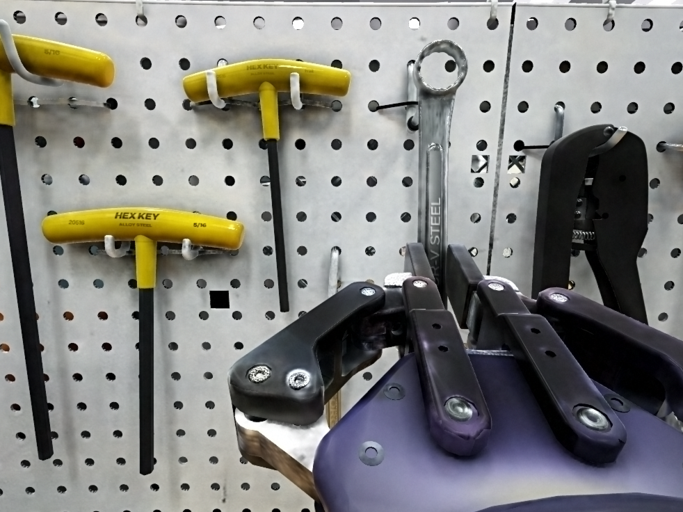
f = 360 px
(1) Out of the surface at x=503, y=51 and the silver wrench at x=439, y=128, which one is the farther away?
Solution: The surface at x=503, y=51 lies farther out.
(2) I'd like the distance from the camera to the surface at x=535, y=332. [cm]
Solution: 9.5 cm, roughly.
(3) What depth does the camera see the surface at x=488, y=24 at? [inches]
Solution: About 9.4 in from the camera.
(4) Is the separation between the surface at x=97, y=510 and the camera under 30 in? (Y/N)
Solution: Y
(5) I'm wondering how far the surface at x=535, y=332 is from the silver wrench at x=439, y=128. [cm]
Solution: It's about 11.4 cm.
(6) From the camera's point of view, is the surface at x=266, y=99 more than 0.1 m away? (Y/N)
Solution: Y
